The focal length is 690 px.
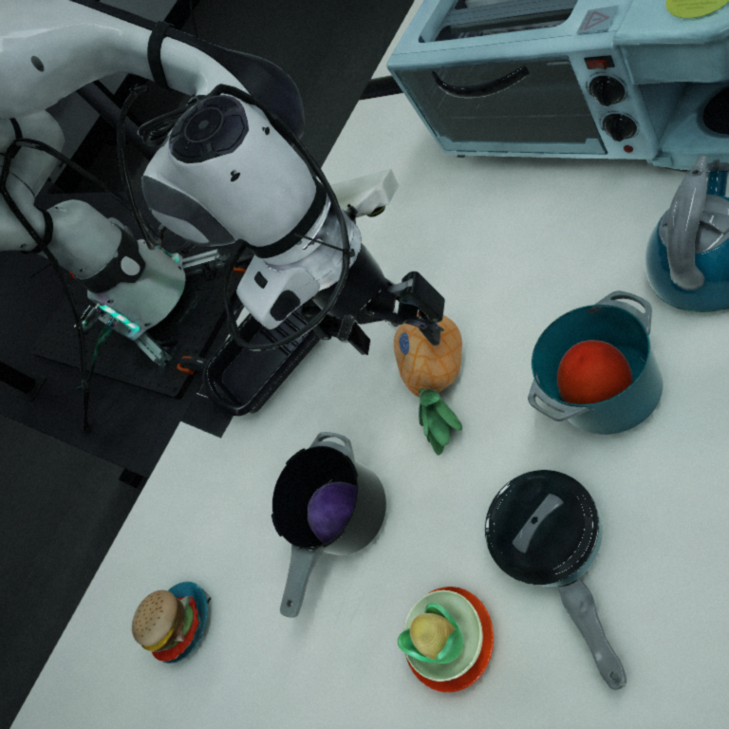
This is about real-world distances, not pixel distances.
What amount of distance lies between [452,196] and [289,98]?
423 millimetres

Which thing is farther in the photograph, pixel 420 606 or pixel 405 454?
pixel 405 454

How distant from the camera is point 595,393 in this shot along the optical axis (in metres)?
0.674

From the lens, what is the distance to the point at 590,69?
737 mm

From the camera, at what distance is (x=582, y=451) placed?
722 millimetres

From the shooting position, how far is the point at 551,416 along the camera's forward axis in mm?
666

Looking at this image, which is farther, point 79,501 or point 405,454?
point 79,501

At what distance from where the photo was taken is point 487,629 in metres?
0.676

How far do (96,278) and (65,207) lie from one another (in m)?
0.122

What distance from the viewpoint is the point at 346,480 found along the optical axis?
2.779 feet

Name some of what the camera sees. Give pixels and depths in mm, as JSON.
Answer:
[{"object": "teal pot", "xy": [606, 327], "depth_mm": 727}, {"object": "toy hamburger", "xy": [161, 629], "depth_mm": 826}, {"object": "saucepan", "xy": [336, 469], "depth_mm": 851}, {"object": "small frying pan", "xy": [610, 663], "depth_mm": 593}, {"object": "blue kettle", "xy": [664, 271], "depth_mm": 714}, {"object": "lid", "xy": [541, 522], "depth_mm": 670}]

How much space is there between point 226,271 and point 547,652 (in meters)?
0.887

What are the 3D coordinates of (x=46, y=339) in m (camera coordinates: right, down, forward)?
(-0.700, -0.055, 1.527)

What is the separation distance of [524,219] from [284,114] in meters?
0.399

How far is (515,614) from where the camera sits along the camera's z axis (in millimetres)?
677

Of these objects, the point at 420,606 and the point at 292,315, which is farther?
the point at 292,315

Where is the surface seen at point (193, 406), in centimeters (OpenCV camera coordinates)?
(-27.0, 6.7, 109.5)

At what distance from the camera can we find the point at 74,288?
1.575 m
